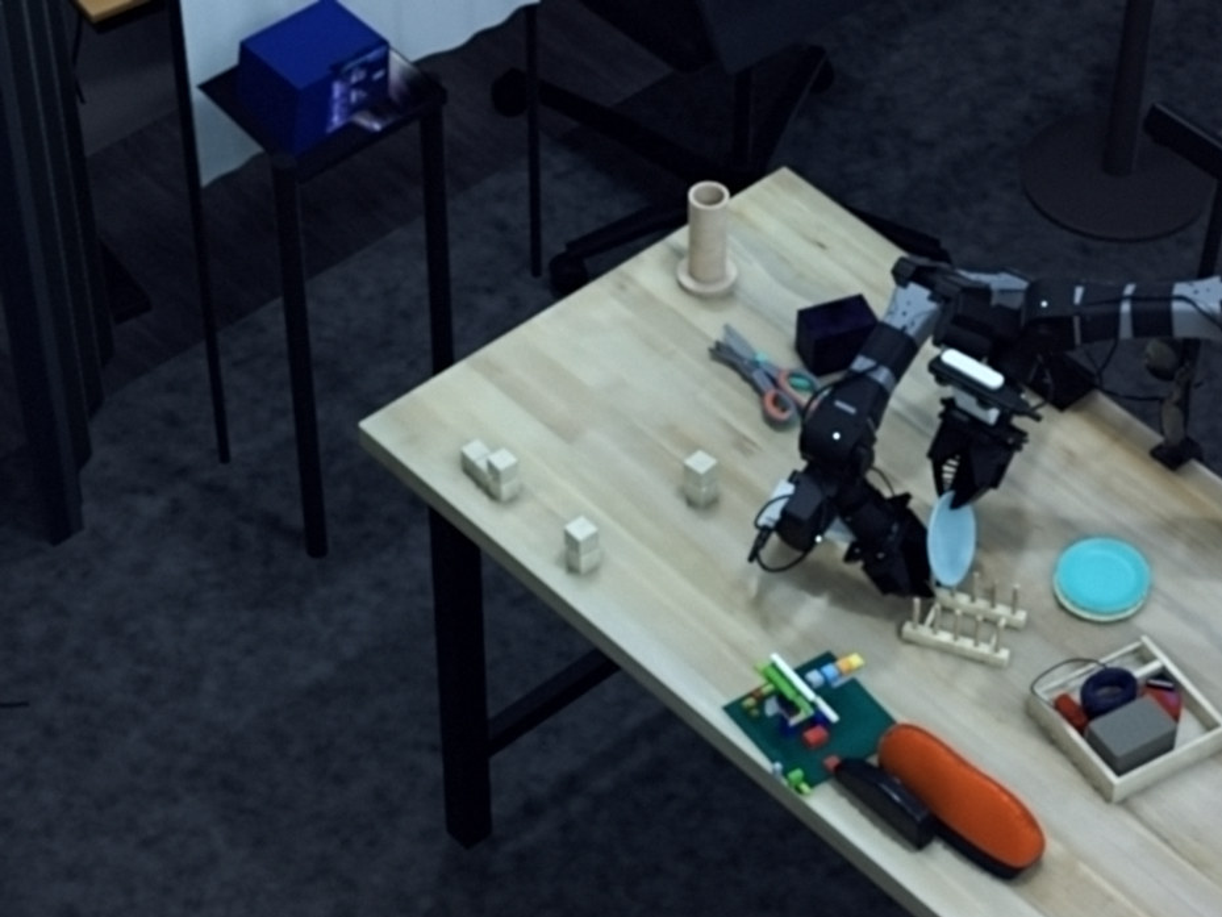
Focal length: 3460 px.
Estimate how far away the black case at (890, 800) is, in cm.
421.6
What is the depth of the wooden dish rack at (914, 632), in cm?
422.9
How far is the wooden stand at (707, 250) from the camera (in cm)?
483.2
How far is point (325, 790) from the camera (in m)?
5.13
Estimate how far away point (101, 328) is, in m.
5.66
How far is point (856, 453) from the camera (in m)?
4.09
